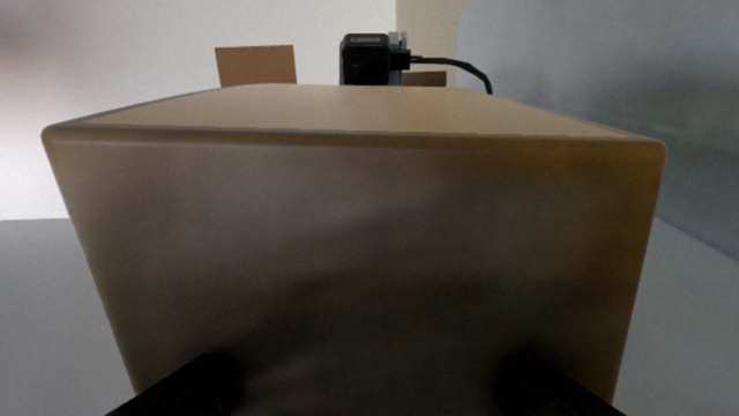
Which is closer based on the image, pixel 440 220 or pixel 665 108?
pixel 440 220

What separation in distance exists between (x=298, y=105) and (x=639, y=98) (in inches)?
19.83

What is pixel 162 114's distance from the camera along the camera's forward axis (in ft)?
0.281

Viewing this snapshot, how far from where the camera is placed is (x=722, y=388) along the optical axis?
20.2 centimetres

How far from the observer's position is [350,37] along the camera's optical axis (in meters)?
0.326

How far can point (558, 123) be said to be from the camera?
0.094 meters

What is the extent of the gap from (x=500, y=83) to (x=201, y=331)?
983 mm

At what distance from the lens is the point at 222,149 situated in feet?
0.233

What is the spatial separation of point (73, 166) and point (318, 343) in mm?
61

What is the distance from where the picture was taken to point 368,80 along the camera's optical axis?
13.42 inches

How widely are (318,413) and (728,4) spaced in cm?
48.1

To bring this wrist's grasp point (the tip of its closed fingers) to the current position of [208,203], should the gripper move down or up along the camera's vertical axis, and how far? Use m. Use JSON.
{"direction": "up", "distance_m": 0.041}

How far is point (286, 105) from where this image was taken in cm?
10.6

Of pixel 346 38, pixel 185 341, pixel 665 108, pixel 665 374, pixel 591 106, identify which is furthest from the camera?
pixel 591 106

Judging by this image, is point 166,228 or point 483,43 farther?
point 483,43

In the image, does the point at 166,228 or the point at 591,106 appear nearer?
the point at 166,228

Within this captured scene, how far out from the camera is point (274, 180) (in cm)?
7.3

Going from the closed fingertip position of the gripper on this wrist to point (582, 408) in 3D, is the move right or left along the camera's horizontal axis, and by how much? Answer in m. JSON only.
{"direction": "right", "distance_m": 0.038}

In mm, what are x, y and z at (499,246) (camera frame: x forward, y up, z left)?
(78, -8, -27)

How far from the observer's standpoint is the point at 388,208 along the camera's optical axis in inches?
2.95

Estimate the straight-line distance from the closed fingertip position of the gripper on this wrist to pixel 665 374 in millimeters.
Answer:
214

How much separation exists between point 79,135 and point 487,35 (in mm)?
1119

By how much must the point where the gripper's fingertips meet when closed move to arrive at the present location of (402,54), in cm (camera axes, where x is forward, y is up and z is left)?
(24.2, 17.7, -3.1)

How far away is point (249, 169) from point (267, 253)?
1.8 cm

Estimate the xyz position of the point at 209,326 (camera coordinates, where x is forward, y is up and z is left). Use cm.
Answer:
(8.4, -2.7, 3.6)

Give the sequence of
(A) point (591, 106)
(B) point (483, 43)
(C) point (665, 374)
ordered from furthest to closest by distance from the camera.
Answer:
(B) point (483, 43) → (A) point (591, 106) → (C) point (665, 374)

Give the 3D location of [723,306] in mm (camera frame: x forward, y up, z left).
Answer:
(266, -70, -252)
